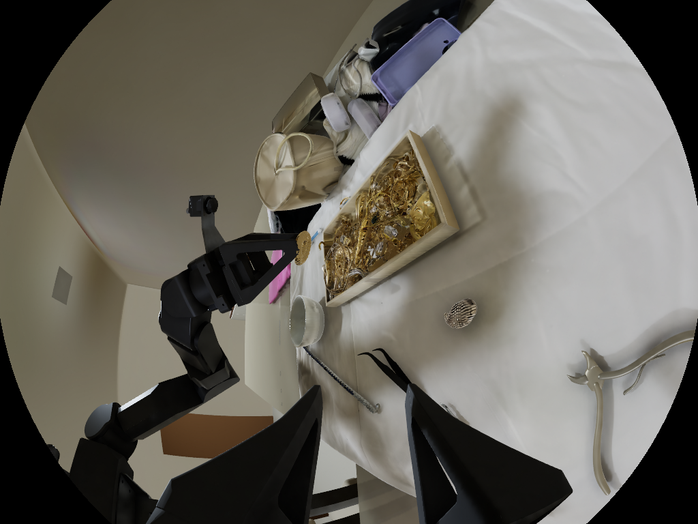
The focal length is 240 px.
I want the one farther from the camera, the silver nippers near x=589, y=377 or the round beige bag near x=301, y=157.
Answer: the round beige bag
How far does the camera sit from the white bowl near x=313, y=323?
Answer: 35.4 cm
Need to know how much deeper the ribbed gold jewellery near x=304, y=250 is than the spot at pixel x=452, y=414.
Answer: 12.0 cm
